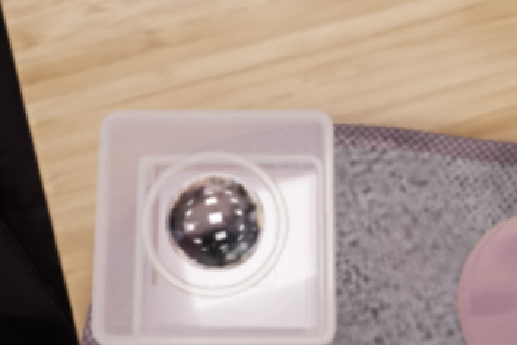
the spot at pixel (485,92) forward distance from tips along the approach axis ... 0.18 metres
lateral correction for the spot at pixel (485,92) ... Right
